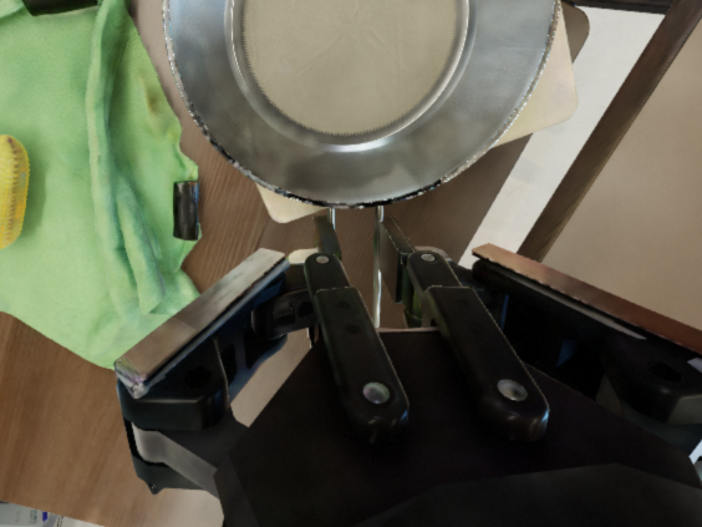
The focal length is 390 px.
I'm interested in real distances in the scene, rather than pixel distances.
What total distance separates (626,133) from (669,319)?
0.346ft

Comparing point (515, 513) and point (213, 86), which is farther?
point (213, 86)

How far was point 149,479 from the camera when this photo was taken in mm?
90

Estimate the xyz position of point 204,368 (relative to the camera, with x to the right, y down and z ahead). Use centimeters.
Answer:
(-3.4, 2.1, 8.7)

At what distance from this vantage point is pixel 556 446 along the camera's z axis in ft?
0.279

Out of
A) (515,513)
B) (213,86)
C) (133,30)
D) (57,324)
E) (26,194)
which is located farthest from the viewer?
(57,324)

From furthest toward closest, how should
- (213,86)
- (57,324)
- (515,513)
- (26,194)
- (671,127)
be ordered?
(57,324), (26,194), (671,127), (213,86), (515,513)

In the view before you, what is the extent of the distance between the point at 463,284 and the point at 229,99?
10.8cm

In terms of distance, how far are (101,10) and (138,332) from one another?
0.253 meters

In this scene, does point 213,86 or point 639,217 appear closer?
point 213,86

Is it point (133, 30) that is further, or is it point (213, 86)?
point (133, 30)

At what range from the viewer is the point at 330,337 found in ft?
0.307

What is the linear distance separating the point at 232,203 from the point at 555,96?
0.219 metres

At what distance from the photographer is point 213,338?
3.75 inches

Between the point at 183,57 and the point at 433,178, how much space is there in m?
0.106

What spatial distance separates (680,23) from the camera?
0.549 ft

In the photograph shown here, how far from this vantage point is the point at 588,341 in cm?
11.7

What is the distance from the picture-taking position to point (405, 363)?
99 millimetres

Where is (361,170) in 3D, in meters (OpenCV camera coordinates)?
(0.001, -0.042, 0.163)

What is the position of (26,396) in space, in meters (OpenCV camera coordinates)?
(-0.318, 0.125, 0.351)

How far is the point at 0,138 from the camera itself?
21.0 cm

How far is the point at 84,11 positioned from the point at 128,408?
0.883ft

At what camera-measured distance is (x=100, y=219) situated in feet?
0.798
